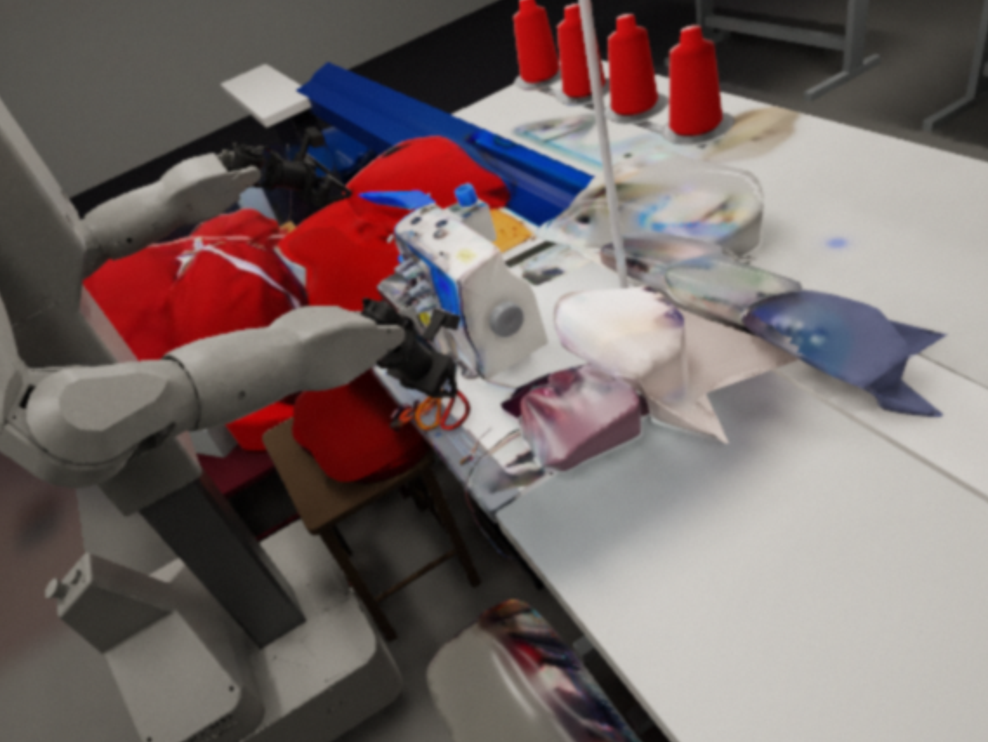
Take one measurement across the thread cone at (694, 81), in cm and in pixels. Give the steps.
True size ≈ 6.1 cm
Endpoints: (668, 81), (718, 81)
Size in the image = 718 - 668 = 50 px
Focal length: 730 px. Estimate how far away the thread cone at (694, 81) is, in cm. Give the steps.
Depth = focal length * true size / size in the image = 730 * 6.1 / 50 = 89.1 cm
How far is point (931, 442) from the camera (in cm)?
103.7
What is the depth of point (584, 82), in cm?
114.8
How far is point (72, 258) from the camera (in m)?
1.052
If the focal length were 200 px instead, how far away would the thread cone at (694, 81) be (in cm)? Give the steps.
Depth = focal length * true size / size in the image = 200 * 6.1 / 50 = 24.4 cm
